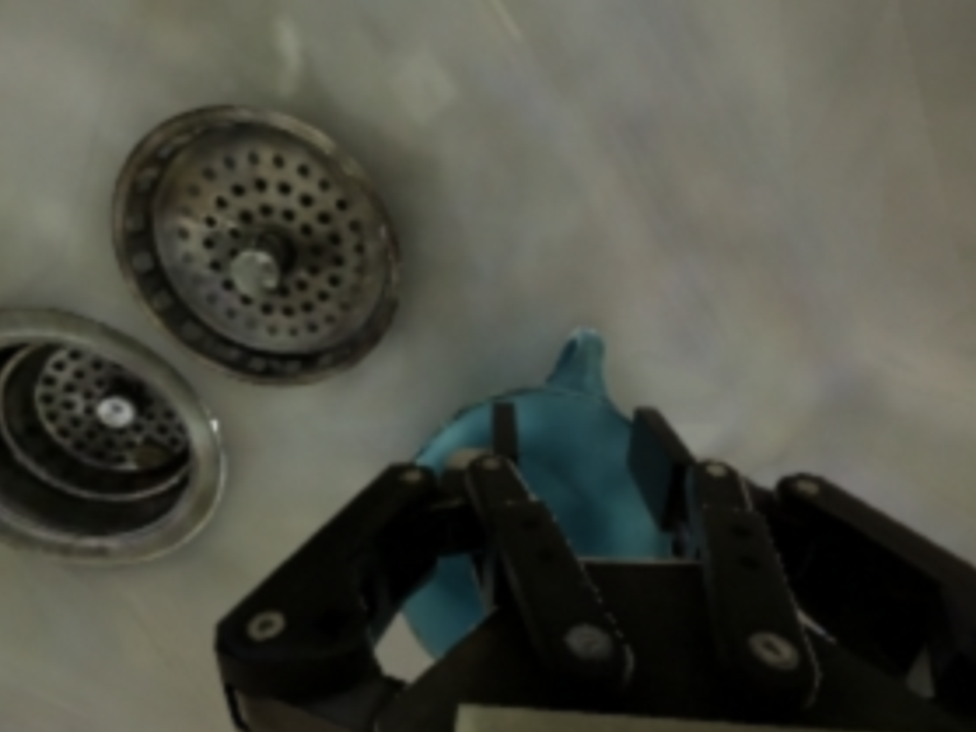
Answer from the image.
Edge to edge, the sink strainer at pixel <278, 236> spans 8.2cm.
